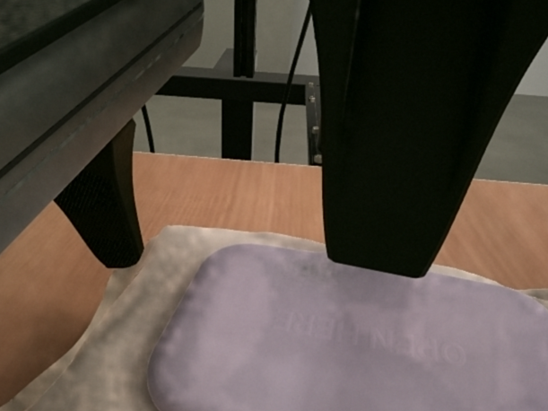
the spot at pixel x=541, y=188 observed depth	378mm
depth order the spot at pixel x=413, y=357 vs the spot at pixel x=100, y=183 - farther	The spot at pixel x=100, y=183
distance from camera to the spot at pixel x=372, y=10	88mm
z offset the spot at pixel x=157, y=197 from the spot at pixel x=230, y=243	155mm
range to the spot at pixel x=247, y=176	367mm
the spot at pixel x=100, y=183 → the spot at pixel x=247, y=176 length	186mm
